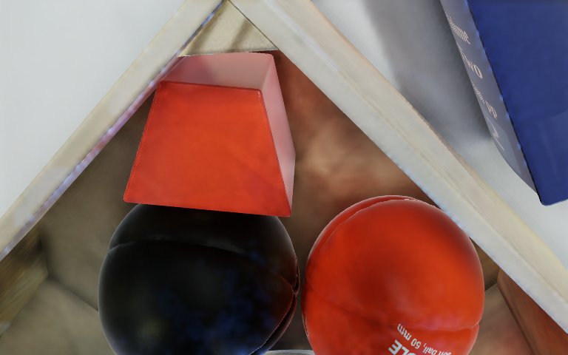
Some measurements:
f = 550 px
Question: How far back from the lens is the red block located at (186,140)?
Answer: 12.4 cm

Question: In this image, which is closer: the spot at pixel (450,122) or the spot at pixel (526,58)?
Answer: the spot at pixel (526,58)

Question: How much distance lies between the spot at pixel (549,60) and the red block located at (186,140), point to point?
Answer: 7.8 cm

Question: I want to know how far the spot at pixel (465,238) is from the camera.
Answer: 14.4 cm

Question: Could you check which is nearer to the camera, the spot at pixel (338,70) or the spot at pixel (297,201)?
Answer: the spot at pixel (338,70)

Question: Measure the spot at pixel (465,238) to the spot at pixel (195,24), straight line.
Answer: 9.0 cm

